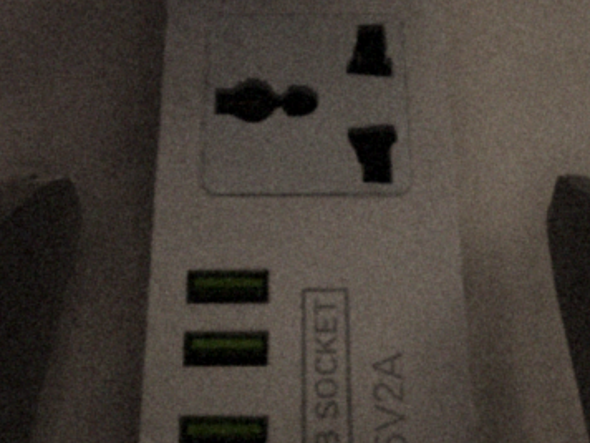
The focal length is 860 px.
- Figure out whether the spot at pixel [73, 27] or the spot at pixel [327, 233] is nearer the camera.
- The spot at pixel [327, 233]
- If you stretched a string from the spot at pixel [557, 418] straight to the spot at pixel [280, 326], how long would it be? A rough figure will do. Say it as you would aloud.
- Six centimetres
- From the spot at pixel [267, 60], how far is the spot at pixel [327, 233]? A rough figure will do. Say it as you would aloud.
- Three centimetres
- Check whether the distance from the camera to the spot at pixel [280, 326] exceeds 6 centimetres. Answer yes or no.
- Yes
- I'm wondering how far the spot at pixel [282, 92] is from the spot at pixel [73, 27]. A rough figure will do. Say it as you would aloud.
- Six centimetres
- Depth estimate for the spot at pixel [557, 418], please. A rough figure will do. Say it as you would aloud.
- Sixteen centimetres
